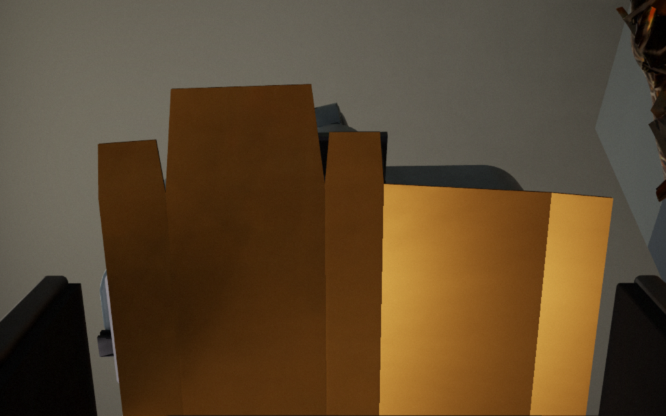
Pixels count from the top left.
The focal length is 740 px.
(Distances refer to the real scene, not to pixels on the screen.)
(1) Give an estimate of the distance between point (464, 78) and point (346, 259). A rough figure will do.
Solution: About 175 cm, straight-line.
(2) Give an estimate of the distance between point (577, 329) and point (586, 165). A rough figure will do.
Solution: About 179 cm, straight-line.
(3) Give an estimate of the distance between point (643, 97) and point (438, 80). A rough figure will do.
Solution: About 63 cm, straight-line.
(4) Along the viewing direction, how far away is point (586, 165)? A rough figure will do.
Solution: Its depth is about 181 cm.
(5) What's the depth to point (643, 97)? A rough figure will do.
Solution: I'd estimate 128 cm.
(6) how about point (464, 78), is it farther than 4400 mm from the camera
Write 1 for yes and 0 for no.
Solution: 0
